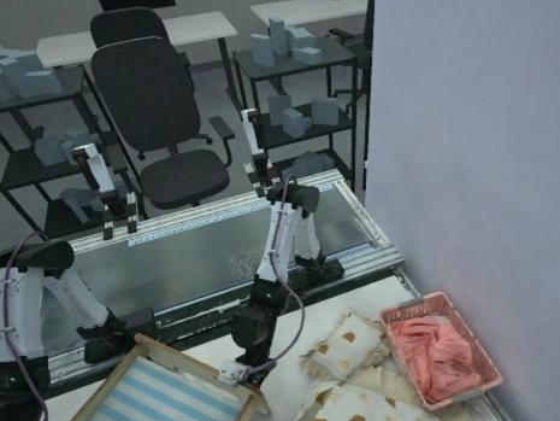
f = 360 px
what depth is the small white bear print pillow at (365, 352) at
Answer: 36.0 inches
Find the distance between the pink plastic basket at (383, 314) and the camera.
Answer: 38.7 inches
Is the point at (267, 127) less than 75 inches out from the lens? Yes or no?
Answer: no
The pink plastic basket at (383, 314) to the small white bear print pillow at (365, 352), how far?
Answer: 5.1 inches
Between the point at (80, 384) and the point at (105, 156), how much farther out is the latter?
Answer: 53.9 inches
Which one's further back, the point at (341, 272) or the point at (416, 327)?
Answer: the point at (341, 272)
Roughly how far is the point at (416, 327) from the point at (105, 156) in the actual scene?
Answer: 84.2 inches
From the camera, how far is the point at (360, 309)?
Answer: 42.8 inches
